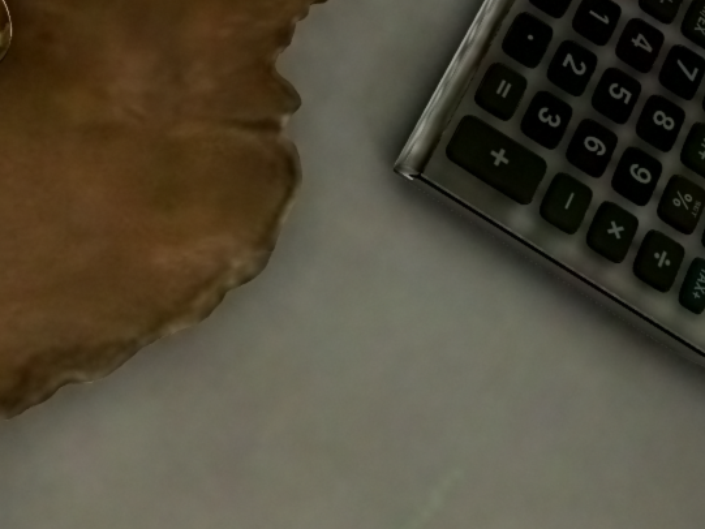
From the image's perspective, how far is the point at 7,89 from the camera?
25.7cm

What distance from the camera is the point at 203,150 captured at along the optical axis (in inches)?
9.91

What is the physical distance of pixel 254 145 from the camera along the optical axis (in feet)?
0.822

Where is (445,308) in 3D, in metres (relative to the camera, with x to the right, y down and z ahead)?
(0.023, 0.011, 0.304)

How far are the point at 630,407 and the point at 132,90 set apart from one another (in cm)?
15.3

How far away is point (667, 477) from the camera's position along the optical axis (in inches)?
12.40

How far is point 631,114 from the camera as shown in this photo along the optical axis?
0.320 metres

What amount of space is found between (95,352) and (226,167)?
49 mm

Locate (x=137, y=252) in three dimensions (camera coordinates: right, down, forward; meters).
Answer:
(-0.044, -0.003, 0.240)

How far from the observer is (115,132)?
0.254m

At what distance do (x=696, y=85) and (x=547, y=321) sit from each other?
0.078 metres

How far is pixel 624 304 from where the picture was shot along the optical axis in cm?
30.6

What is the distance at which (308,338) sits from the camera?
0.290m

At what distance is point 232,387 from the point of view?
0.920ft

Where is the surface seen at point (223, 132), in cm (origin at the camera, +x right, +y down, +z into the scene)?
(-2.8, -2.9, 25.3)
